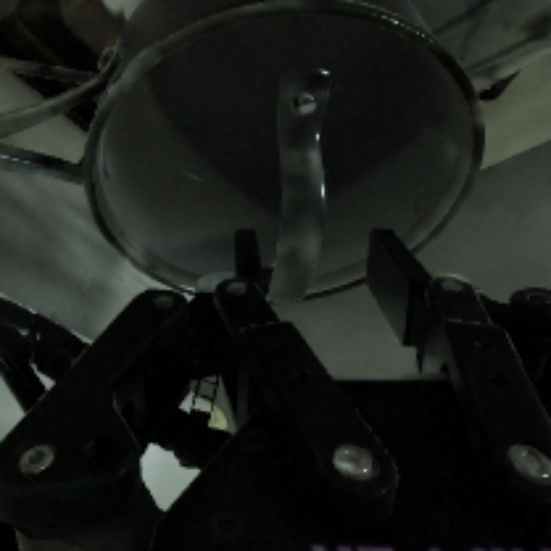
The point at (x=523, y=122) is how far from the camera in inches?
Roughly 13.5 inches.
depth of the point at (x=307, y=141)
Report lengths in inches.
Roughly 6.5 inches.
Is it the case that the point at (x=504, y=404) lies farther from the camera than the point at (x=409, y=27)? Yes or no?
No.
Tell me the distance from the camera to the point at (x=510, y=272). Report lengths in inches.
Roughly 14.4 inches.
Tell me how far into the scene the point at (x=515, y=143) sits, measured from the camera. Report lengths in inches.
Roughly 13.8 inches.
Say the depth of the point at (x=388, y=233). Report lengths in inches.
Roughly 6.5 inches.
